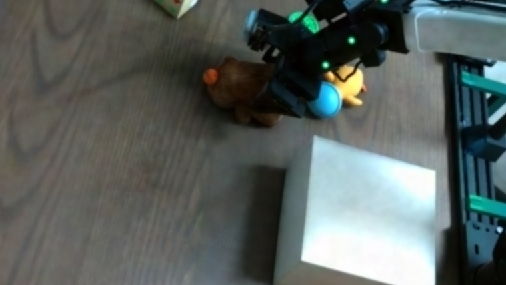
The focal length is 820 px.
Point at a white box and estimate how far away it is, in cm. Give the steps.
Location: (348, 207)
Opposite edges: (281, 208), (434, 248)
Size in pixels = √((434 - 281)² + (248 - 208)²) = 158 px
Physical size ≈ 20.8 cm
Distance from the camera = focal length × physical size / size in pixels = 820 × 20.8 / 158 = 107.9 cm
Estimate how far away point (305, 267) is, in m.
1.015
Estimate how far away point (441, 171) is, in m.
1.267
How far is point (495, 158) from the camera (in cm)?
127.4
